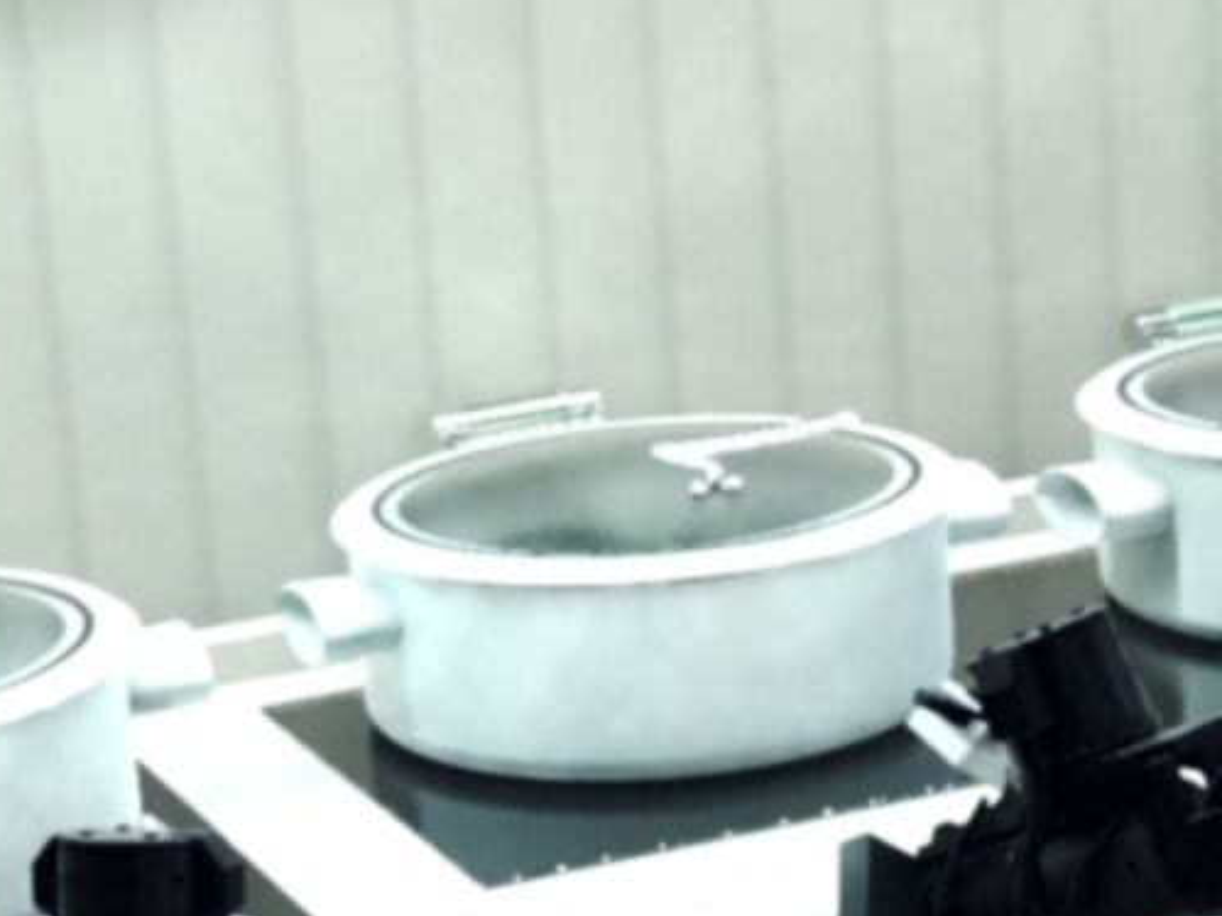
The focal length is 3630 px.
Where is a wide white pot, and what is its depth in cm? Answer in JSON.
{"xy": [495, 640], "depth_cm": 184.7}
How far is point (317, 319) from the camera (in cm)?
211.9
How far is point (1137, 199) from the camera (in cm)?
227.5
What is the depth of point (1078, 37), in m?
2.238
